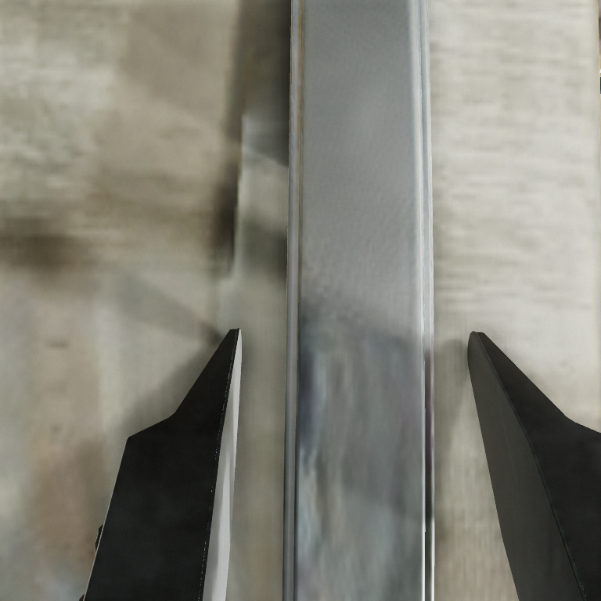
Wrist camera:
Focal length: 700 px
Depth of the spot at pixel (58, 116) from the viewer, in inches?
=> Roughly 5.1 in.
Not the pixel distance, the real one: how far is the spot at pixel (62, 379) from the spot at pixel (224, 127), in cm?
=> Roughly 5.5 cm.
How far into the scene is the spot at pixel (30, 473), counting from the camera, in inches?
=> Roughly 5.0 in.
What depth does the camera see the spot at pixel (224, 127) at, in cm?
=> Roughly 13.0 cm.
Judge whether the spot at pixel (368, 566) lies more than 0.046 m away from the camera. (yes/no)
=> Yes.
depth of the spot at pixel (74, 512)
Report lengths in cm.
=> Roughly 12.5 cm.
